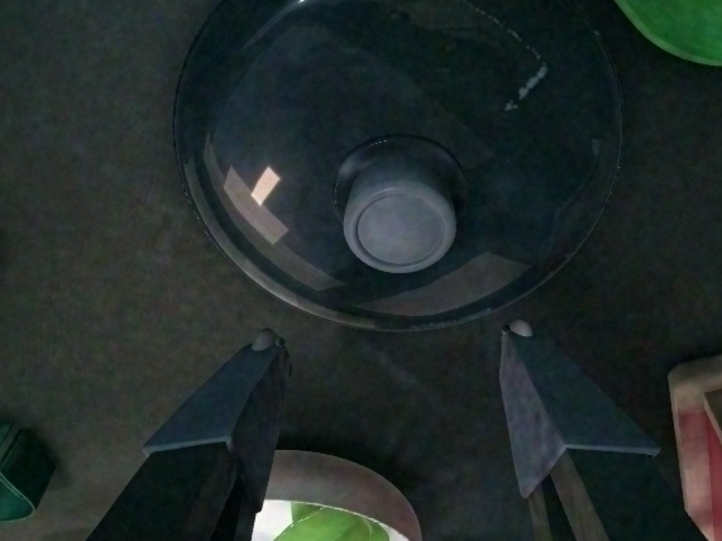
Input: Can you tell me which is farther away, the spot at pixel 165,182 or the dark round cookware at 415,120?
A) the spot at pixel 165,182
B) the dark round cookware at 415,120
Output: A
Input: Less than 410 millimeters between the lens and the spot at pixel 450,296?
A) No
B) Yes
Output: B
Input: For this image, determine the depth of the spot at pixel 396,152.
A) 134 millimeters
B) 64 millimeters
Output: A
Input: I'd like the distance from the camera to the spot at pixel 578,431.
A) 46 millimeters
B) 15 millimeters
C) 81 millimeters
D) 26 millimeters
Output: C
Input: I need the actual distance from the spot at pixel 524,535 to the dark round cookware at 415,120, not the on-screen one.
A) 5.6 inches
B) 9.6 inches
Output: B
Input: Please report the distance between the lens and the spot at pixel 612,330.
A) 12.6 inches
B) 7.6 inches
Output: B
